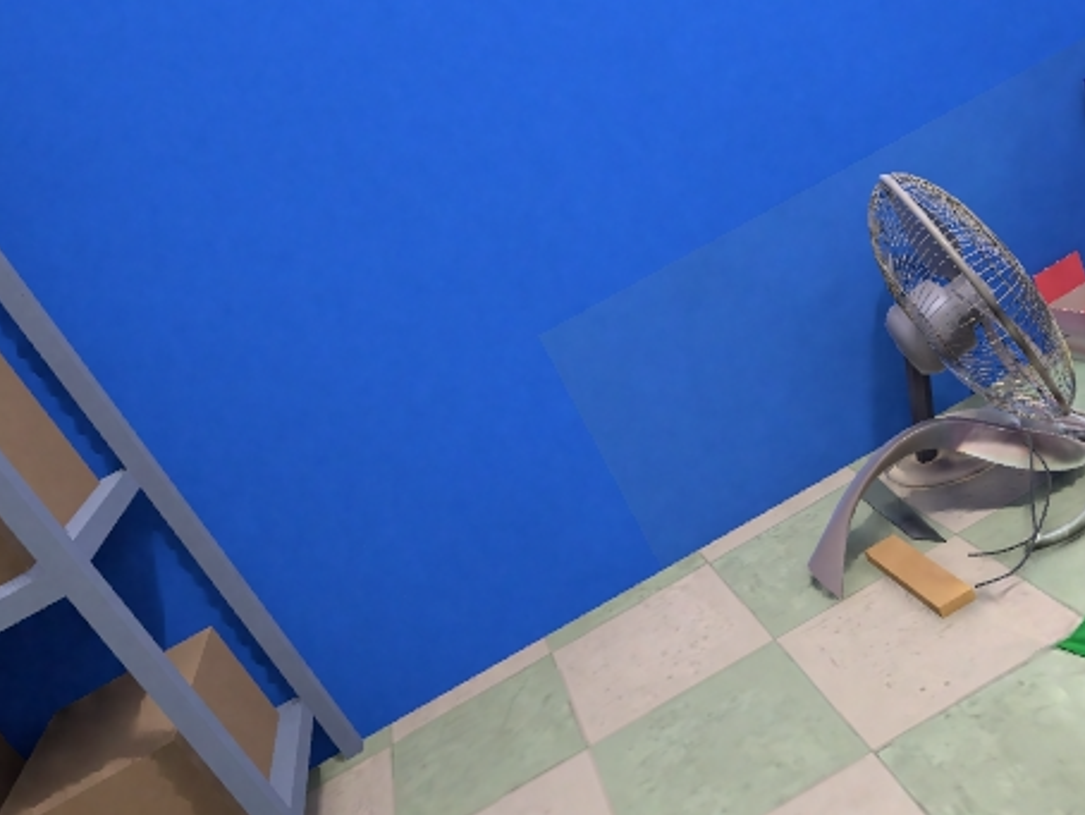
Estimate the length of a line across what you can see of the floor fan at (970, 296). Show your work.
Real span ≈ 20.8 cm
Edges: (887, 321), (1029, 279)
Apparent span = √((1029 − 887)² + (321 − 279)²) = 148 px
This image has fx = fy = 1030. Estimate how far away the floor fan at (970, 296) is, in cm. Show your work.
Distance = focal length × real span / apparent span = 1030 × 20.8 / 148 = 144.8 cm
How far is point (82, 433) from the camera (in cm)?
144.8
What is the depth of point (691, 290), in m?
1.595
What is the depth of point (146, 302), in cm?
141.3
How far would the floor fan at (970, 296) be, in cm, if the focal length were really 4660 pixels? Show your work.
Distance = focal length × real span / apparent span = 4660 × 20.8 / 148 = 654.9 cm
